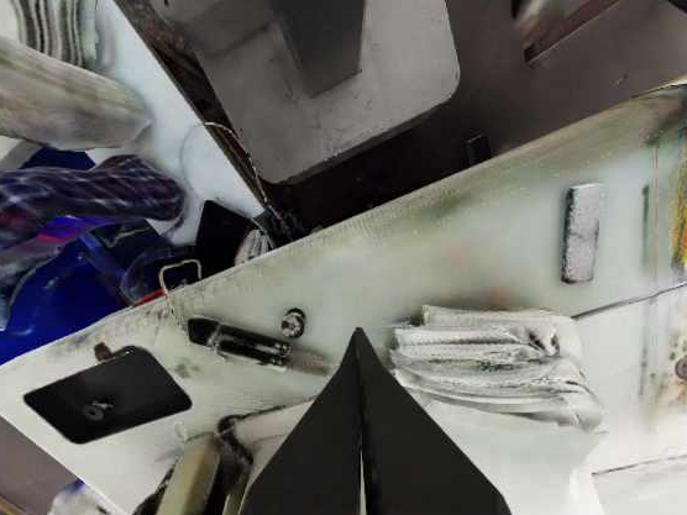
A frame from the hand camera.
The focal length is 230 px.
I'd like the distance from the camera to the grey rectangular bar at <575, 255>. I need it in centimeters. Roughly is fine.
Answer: 14
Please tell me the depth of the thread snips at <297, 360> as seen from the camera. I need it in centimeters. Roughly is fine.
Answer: 16
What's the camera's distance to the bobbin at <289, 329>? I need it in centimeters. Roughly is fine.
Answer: 15
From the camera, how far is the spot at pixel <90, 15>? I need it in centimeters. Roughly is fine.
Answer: 30
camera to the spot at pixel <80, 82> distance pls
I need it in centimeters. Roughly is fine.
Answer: 28
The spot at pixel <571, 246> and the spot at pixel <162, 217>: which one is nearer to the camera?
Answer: spot at pixel <571, 246>
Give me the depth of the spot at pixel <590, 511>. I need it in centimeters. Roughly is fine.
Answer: 18
